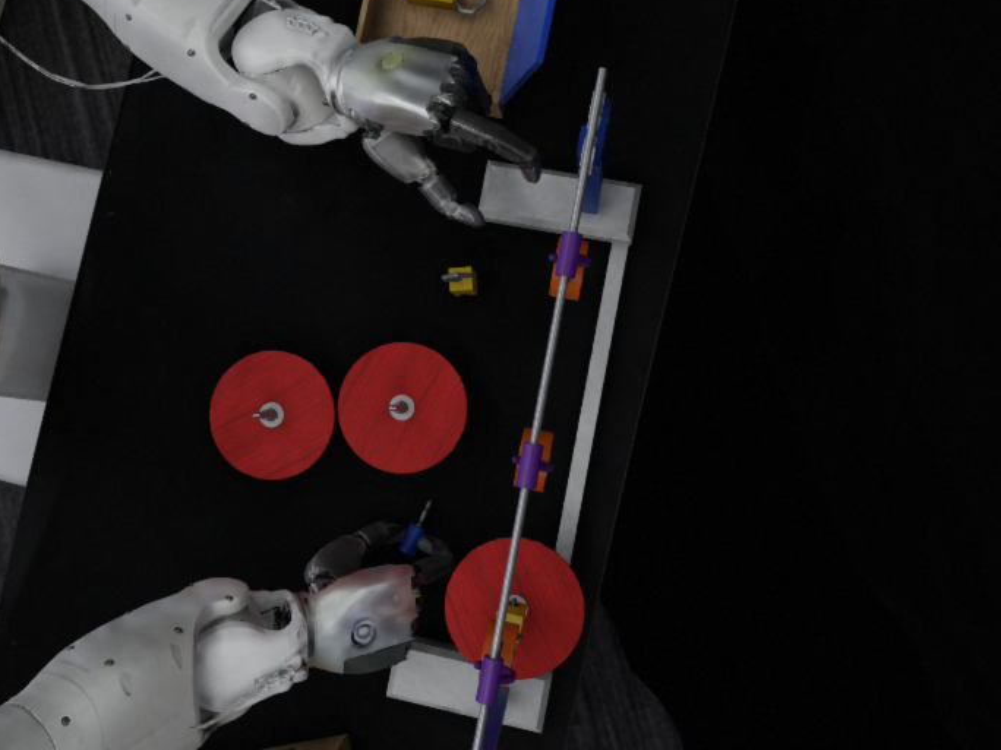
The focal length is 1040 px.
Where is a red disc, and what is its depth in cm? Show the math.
Location: (388, 433)
Opposite edges: (403, 342), (403, 473)
Size in the image = 473 - 342 = 131 px
Real size ≈ 12.4 cm
Depth = focal length × real size / size in the image = 1040 × 12.4 / 131 = 98.4 cm
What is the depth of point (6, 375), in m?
1.19
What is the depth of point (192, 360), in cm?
106.8
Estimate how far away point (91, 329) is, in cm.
108.5
